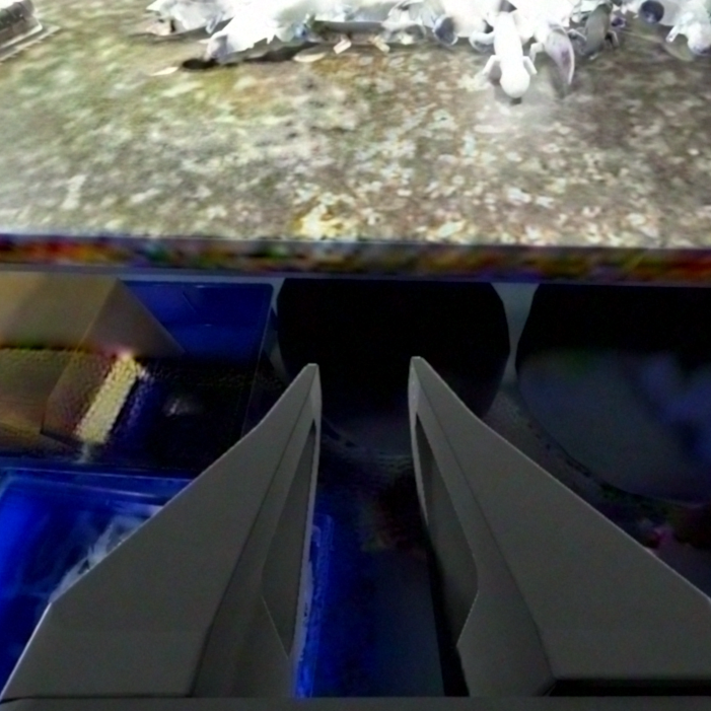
The photo places the cardboard box seen at <73, 373> at a depth of 67 centimetres.
Point <45, 310> is at a depth of 71 centimetres.
Seen from the camera, point <30, 280> lies at a depth of 75 centimetres.
Of point <536, 641> and point <606, 294>, the lower depth value goes to point <536, 641>.
The vector from the cardboard box seen at <73, 373> to point <536, 641> has a length of 79 centimetres.
The camera sees point <255, 443> at a depth of 8 centimetres.
